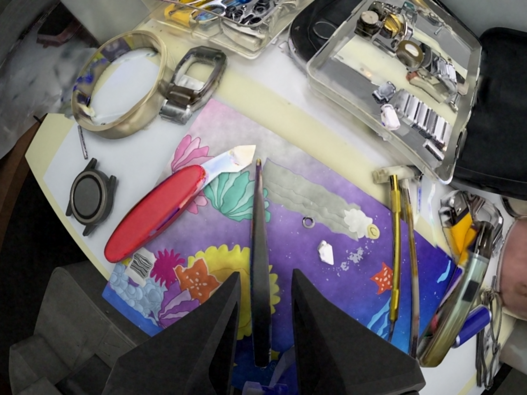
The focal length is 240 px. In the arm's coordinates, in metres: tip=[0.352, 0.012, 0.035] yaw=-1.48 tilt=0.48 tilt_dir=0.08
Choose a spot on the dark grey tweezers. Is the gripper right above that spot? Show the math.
Dark grey tweezers: at (259, 224)
Spot straight below the gripper: (266, 273)
Offset right in the image: about -0.004 m
Offset up in the image: about 0.026 m
Image right, in the arm's axes = (cos(yaw), sin(yaw)) = (cos(-1.48), sin(-1.48)) = (0.091, -0.996)
Image up, in the arm's axes = (-sin(yaw), cos(yaw)) = (0.996, 0.091)
Move = offset right * image right + offset up * image up = -0.004 * (0.091, -0.996) + 0.026 * (0.996, 0.091) = (0.026, 0.006) m
New position = tip + move = (0.352, 0.012) + (0.026, 0.006) = (0.378, 0.018) m
Distance to move = sqrt(0.026^2 + 0.006^2) = 0.027 m
Lined up (within 0.02 m)? 0.027 >= 0.02, so no
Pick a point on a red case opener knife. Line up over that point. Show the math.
Red case opener knife: at (190, 177)
Spot straight below the gripper: (266, 273)
Offset right in the image: about -0.041 m
Offset up in the image: about 0.051 m
Image right, in the arm's axes = (cos(yaw), sin(yaw)) = (cos(-1.48), sin(-1.48)) = (0.091, -0.996)
Image up, in the arm's axes = (-sin(yaw), cos(yaw)) = (0.996, 0.091)
Move = offset right * image right + offset up * image up = -0.041 * (0.091, -0.996) + 0.051 * (0.996, 0.091) = (0.047, 0.045) m
New position = tip + move = (0.352, 0.012) + (0.047, 0.045) = (0.399, 0.057) m
Distance to move = sqrt(0.047^2 + 0.045^2) = 0.065 m
Lined up to begin with (within 0.02 m)? 0.065 >= 0.02, so no
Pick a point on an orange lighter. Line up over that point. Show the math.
Orange lighter: at (458, 205)
Spot straight below the gripper: (266, 273)
Offset right in the image: about 0.134 m
Offset up in the image: about 0.037 m
Image right, in the arm's axes = (cos(yaw), sin(yaw)) = (cos(-1.48), sin(-1.48)) = (0.091, -0.996)
Image up, in the arm's axes = (-sin(yaw), cos(yaw)) = (0.996, 0.091)
Move = offset right * image right + offset up * image up = 0.134 * (0.091, -0.996) + 0.037 * (0.996, 0.091) = (0.049, -0.130) m
New position = tip + move = (0.352, 0.012) + (0.049, -0.130) = (0.401, -0.118) m
Distance to move = sqrt(0.049^2 + (-0.130)^2) = 0.139 m
Lined up to begin with (within 0.02 m)? 0.139 >= 0.02, so no
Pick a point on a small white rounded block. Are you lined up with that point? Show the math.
Small white rounded block: at (386, 116)
Spot straight below the gripper: (266, 273)
Offset right in the image: about 0.070 m
Offset up in the image: about 0.089 m
Image right, in the arm's axes = (cos(yaw), sin(yaw)) = (cos(-1.48), sin(-1.48)) = (0.091, -0.996)
Image up, in the arm's axes = (-sin(yaw), cos(yaw)) = (0.996, 0.091)
Move = offset right * image right + offset up * image up = 0.070 * (0.091, -0.996) + 0.089 * (0.996, 0.091) = (0.095, -0.062) m
New position = tip + move = (0.352, 0.012) + (0.095, -0.062) = (0.447, -0.050) m
Distance to move = sqrt(0.095^2 + (-0.062)^2) = 0.113 m
Lined up (within 0.02 m)? 0.113 >= 0.02, so no
